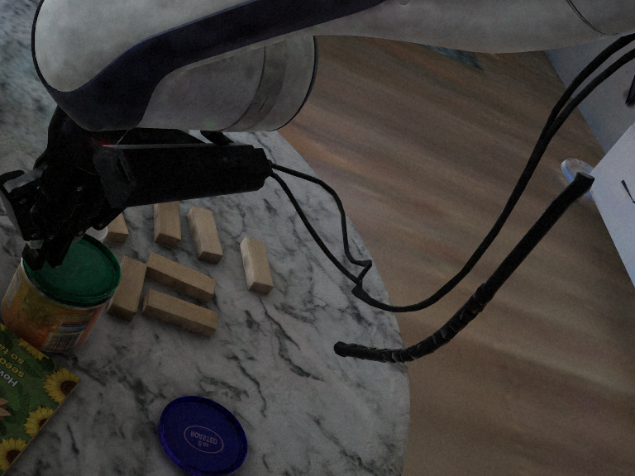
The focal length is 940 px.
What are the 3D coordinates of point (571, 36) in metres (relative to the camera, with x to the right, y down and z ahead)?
(0.117, -0.092, 0.426)

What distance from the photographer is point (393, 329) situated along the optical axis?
113.4 cm

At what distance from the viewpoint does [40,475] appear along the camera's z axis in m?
0.745

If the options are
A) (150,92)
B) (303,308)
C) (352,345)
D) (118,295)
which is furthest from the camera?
(303,308)

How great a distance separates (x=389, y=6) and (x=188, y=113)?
17.3 centimetres

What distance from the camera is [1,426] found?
0.748 meters

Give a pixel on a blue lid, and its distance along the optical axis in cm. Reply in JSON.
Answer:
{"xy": [187, 422], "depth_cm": 85.4}

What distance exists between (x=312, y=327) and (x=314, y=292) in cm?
6.3

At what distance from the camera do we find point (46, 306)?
80.4 centimetres

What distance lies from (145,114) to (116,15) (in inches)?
2.48

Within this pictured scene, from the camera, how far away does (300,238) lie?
117.5cm

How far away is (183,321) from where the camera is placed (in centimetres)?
94.1

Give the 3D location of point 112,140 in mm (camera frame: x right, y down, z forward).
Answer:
(-150, -71, 686)

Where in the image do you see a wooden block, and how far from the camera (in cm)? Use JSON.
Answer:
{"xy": [167, 308], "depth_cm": 93.6}

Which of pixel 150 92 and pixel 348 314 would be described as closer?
pixel 150 92

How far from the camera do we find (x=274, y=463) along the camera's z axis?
0.879 metres

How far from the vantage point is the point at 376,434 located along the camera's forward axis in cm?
98.0

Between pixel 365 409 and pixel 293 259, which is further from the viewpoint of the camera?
pixel 293 259

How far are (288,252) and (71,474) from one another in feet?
1.468
